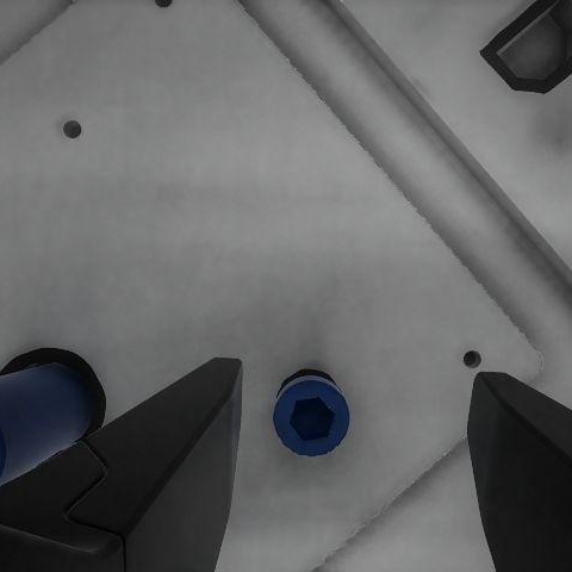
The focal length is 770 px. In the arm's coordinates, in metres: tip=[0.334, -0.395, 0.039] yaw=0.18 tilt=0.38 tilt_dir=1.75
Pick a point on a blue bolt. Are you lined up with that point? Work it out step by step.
Blue bolt: at (318, 428)
Spot straight below the gripper: (341, 376)
Gap right in the picture ≈ -0.004 m
Gap up in the picture ≈ -0.007 m
Picture right, in the arm's axes = (cos(yaw), sin(yaw)) = (cos(0.18), sin(0.18)) = (0.984, 0.179)
Picture up, in the arm's axes = (-sin(yaw), cos(yaw)) = (-0.179, 0.984)
Move = gap right × picture right + gap up × picture up = -0.004 × (0.984, 0.179) + (-0.007) × (-0.179, 0.984) = (-0.003, -0.008) m
New position = tip + move = (0.334, -0.395) + (-0.003, -0.008) = (0.331, -0.403) m
Length of the move = √((-0.003)² + (-0.008)²) = 0.009 m
Lined up (within 0.02 m)? 0.009 < 0.02, so yes
